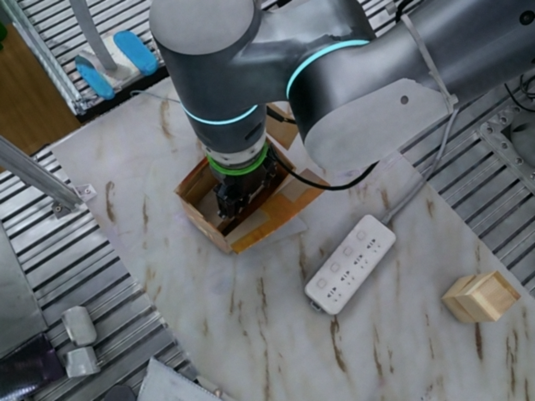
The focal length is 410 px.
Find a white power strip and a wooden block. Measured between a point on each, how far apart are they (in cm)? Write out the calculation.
White power strip: at (349, 274), depth ≈ 78.4 cm
Wooden block: at (496, 289), depth ≈ 69.3 cm
Offset across the image ≈ 23.2 cm
Depth offset = 78.4 - 69.3 = 9.1 cm
Straight-line distance = √(offset across the image² + depth offset²) = √(23.2² + 9.1²) = 24.9 cm
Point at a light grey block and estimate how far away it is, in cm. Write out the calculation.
Location: (85, 356)
Opposite edges: (80, 348), (88, 374)
Apparent size = √((88 - 80)² + (374 - 348)²) = 27 px
Actual size ≈ 4.6 cm
Depth = focal length × actual size / apparent size = 410 × 4.6 / 27 = 69.9 cm
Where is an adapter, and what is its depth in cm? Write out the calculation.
Location: (73, 319)
Opposite edges: (71, 308), (87, 344)
Apparent size = √((87 - 71)² + (344 - 308)²) = 39 px
Actual size ≈ 7.2 cm
Depth = focal length × actual size / apparent size = 410 × 7.2 / 39 = 75.7 cm
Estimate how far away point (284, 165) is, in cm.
49.8
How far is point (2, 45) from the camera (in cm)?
179.0
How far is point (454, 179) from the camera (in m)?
0.89
